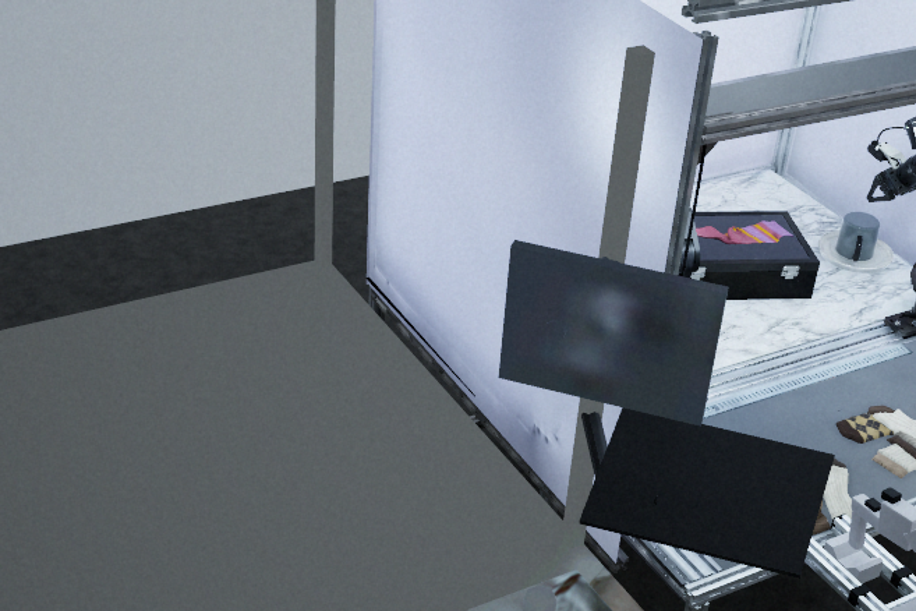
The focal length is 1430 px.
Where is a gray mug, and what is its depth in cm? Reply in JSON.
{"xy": [855, 228], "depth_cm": 345.6}
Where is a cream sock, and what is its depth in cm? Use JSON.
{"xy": [901, 452], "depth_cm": 287.9}
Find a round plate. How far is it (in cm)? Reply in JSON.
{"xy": [881, 254], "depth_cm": 353.7}
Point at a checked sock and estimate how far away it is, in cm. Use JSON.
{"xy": [856, 430], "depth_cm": 292.6}
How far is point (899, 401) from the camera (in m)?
3.042
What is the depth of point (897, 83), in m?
2.511
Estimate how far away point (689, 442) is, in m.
2.209
